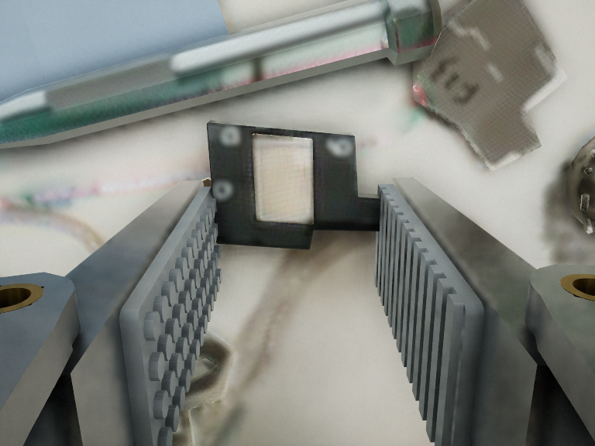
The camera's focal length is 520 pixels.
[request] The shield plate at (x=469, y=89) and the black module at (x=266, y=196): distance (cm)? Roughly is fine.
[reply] around 5 centimeters
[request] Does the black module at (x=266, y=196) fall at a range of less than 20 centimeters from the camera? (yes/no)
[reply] yes
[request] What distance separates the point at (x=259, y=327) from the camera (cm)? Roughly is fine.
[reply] around 13 centimeters
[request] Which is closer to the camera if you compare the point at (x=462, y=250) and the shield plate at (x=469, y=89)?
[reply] the point at (x=462, y=250)
